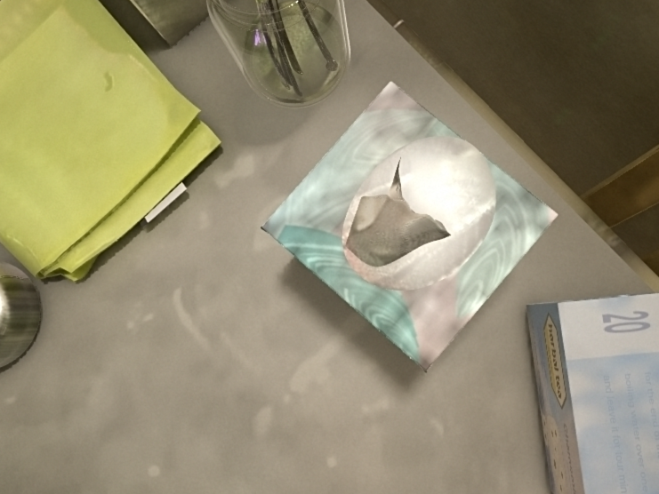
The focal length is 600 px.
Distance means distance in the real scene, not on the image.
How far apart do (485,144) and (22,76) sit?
35.0cm

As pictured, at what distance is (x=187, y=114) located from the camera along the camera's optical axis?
1.402 feet

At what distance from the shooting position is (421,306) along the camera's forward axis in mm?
302

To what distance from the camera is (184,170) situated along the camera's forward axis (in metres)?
0.437

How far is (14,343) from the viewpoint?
0.428 m

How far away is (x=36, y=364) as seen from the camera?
45.1cm

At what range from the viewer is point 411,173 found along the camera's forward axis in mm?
310

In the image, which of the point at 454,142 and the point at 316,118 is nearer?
the point at 454,142

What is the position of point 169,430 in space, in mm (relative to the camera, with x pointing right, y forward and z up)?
(-115, 436, -132)

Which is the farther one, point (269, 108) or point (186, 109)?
point (269, 108)

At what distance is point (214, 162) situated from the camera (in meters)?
0.455

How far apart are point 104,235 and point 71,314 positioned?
0.068 meters

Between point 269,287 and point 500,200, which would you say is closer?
point 500,200

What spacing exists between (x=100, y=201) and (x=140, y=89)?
0.086 meters

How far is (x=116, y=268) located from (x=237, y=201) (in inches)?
4.11

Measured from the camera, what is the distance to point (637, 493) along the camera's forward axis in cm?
32.6

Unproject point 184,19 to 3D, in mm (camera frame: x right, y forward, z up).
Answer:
(-110, 451, 172)
